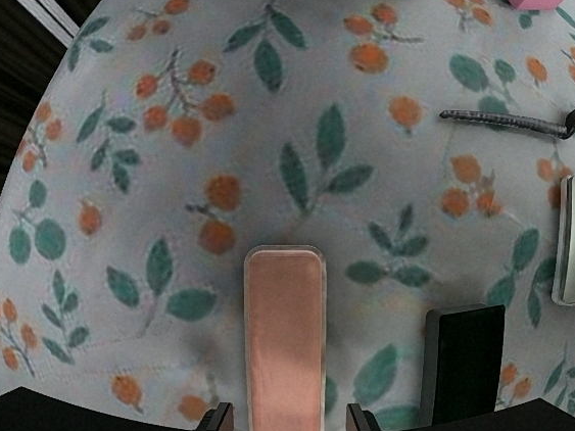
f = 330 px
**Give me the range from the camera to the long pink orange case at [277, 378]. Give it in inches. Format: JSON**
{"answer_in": 7.0}

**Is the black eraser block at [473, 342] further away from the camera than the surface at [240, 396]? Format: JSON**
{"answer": false}

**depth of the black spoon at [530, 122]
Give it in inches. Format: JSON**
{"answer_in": 7.8}

